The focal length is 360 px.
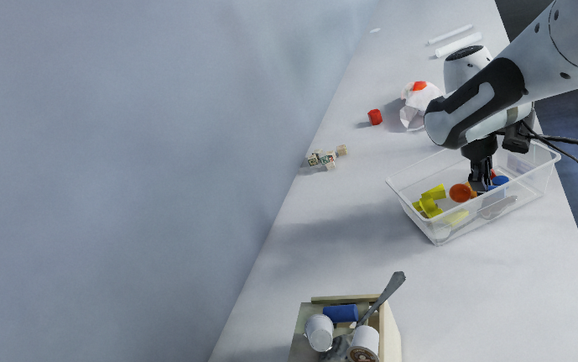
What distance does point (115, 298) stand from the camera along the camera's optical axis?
2.103 ft

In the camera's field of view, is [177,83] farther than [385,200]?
No

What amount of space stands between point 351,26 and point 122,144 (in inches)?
71.49

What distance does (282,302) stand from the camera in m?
0.878

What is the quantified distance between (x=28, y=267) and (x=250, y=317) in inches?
19.70

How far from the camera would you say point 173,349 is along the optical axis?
74.4 cm

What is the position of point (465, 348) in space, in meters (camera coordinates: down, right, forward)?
(0.301, 0.318, 0.643)

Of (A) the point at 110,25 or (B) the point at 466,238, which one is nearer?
(A) the point at 110,25

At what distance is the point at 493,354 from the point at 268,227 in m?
0.665

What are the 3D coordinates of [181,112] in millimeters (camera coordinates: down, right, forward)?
(-158, -248, 824)

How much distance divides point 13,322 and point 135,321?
206mm

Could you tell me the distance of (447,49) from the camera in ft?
5.266

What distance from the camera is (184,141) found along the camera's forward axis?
2.700ft

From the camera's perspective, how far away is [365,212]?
101.4 cm

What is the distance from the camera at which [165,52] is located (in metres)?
0.797

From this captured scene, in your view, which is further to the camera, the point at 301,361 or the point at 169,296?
the point at 169,296

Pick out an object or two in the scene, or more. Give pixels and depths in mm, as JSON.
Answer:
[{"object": "metal spoon", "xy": [340, 358], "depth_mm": 580}, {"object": "blue cylinder", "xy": [351, 312], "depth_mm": 609}, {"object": "white cylinder", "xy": [440, 53], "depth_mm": 1609}, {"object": "white container", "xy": [365, 354], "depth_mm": 539}, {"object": "white crumpled bag", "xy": [420, 97], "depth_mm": 1243}]

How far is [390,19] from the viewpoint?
238.3 cm
